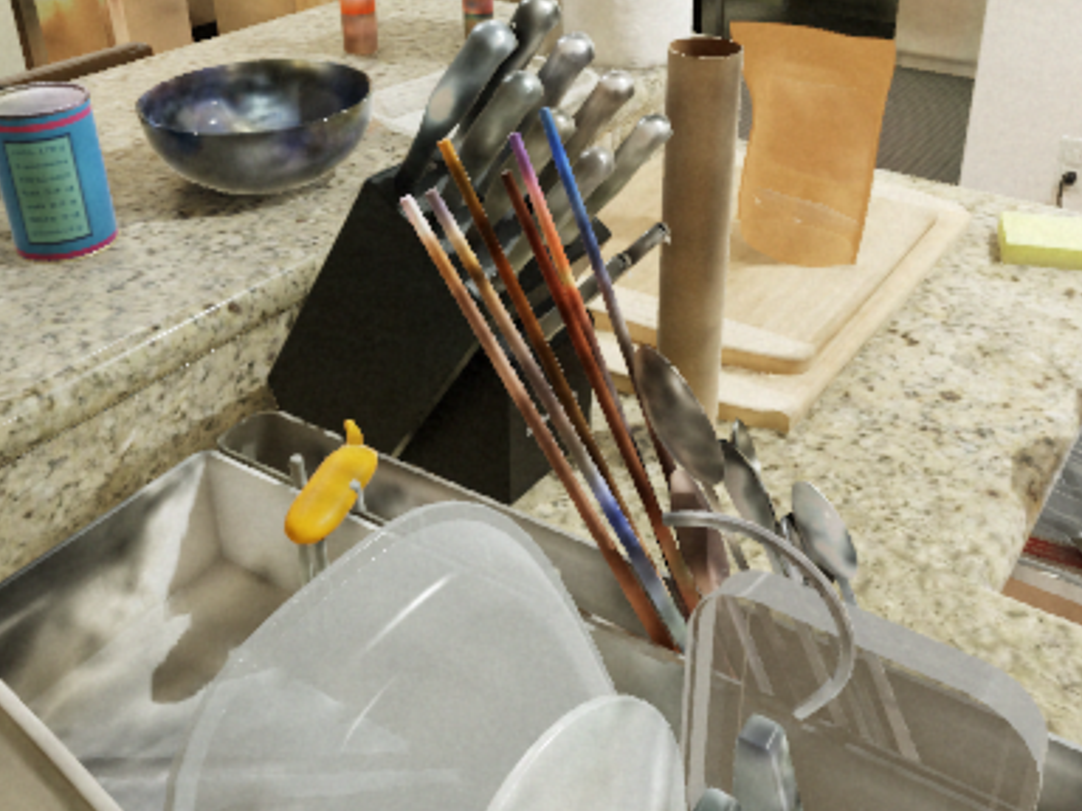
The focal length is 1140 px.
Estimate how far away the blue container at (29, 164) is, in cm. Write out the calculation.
Real size ≈ 13.0 cm
Edge pixels: (30, 84), (67, 261)
Size in the image = sqrt((67 - 30)^2 + (261 - 84)^2) = 181 px
Depth = focal length * real size / size in the image = 1140 * 13.0 / 181 = 81.9 cm
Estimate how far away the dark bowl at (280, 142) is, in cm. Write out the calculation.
Real size ≈ 17.1 cm
Edge pixels: (140, 126), (369, 126)
Size in the image = 369 - 140 = 229 px
Depth = focal length * real size / size in the image = 1140 * 17.1 / 229 = 85.1 cm
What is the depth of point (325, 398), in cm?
76.6
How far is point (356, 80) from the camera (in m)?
0.964
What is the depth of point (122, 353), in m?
0.696
